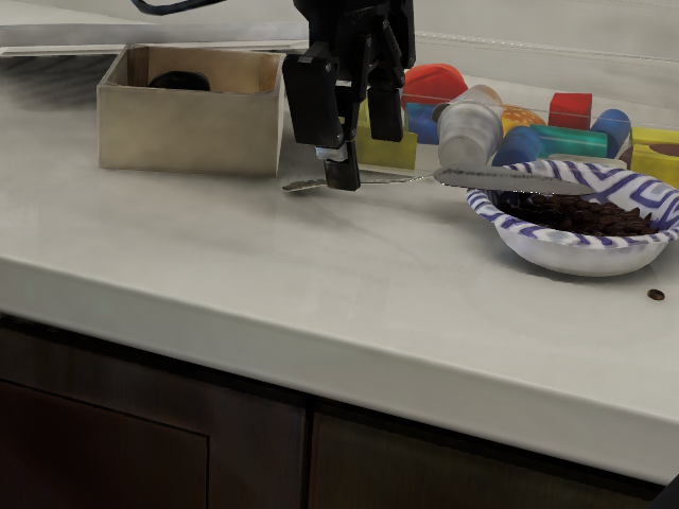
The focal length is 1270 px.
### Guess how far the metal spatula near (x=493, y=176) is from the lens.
around 856 mm

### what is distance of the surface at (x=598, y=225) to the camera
around 864 mm

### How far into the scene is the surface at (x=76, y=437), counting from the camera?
around 829 mm

